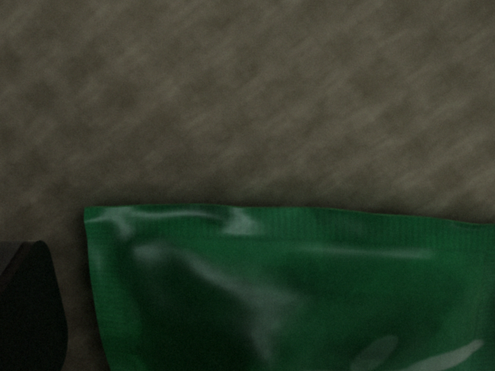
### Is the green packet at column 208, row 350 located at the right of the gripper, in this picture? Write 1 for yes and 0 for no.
0

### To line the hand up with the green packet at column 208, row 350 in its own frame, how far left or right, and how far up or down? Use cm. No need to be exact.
left: 2 centimeters; down: 3 centimeters

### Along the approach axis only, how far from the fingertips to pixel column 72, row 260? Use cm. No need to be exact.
about 2 centimeters

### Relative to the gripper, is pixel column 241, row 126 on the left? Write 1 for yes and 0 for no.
1

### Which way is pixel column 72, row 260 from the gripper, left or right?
left

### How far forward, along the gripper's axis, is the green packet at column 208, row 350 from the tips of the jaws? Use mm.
about 14 millimeters

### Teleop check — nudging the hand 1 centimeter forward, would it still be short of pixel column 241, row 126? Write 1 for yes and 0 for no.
1

